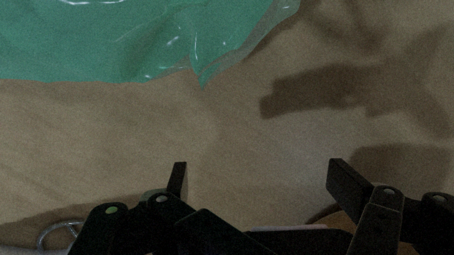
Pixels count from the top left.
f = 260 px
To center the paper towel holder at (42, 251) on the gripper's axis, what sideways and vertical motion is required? 9.6 inches to the left, 6.8 inches down
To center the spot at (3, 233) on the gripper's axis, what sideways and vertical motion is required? 11.0 inches to the left, 5.5 inches down
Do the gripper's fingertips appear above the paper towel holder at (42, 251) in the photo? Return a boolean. True
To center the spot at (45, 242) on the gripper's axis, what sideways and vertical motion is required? 9.4 inches to the left, 6.3 inches down
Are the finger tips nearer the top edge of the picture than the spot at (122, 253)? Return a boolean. True
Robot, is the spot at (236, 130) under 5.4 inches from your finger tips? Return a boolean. True
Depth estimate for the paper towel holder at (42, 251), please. Approximately 12.8 inches
